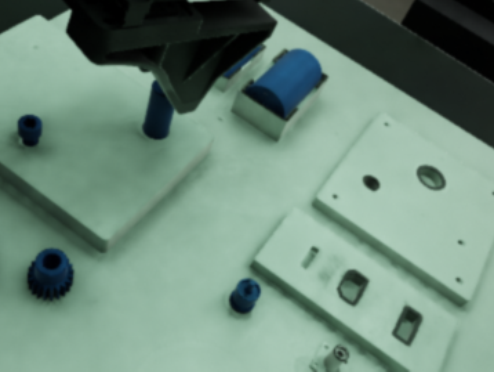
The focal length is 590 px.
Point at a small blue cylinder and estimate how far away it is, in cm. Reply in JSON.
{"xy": [29, 133], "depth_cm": 32.1}
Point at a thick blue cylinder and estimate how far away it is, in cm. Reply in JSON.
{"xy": [291, 73], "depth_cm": 40.4}
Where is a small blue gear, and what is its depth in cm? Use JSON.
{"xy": [55, 281], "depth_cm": 28.7}
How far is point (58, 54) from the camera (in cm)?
38.2
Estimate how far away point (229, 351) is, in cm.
30.4
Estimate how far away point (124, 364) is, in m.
0.285
